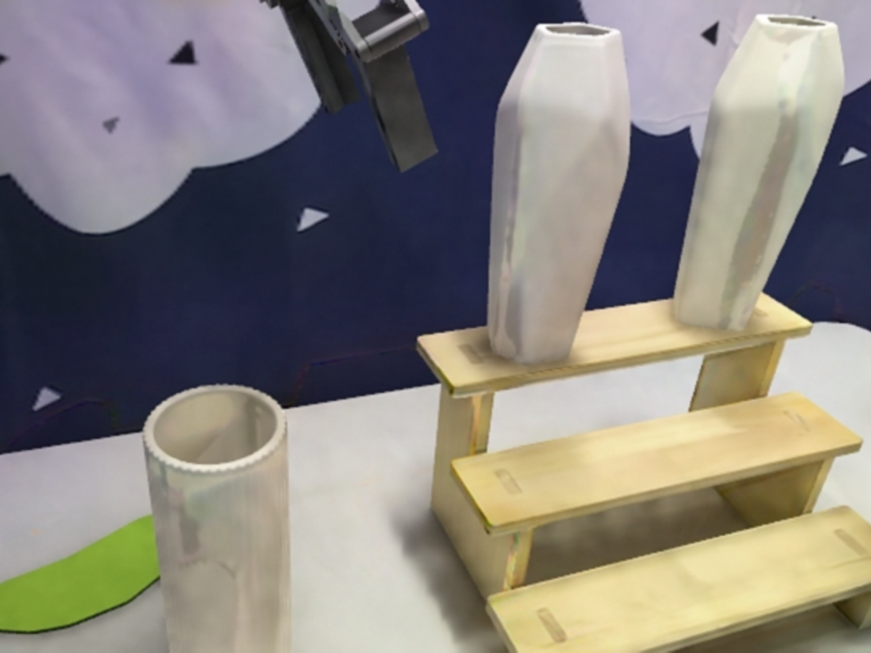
Before I do anything, I need to know how wide the white faceted vase at pixel column 565, row 203 is.
Options: 20 cm | 13 cm | 8 cm
8 cm

Let me know the length of the white faceted vase at pixel column 565, row 203.
Options: 76 cm | 22 cm | 50 cm | 33 cm
22 cm

Who's closer to the camera, the white faceted vase at pixel column 565, row 203 or the light wooden tiered shelf at pixel column 773, row 449?
Options: the white faceted vase | the light wooden tiered shelf
the white faceted vase

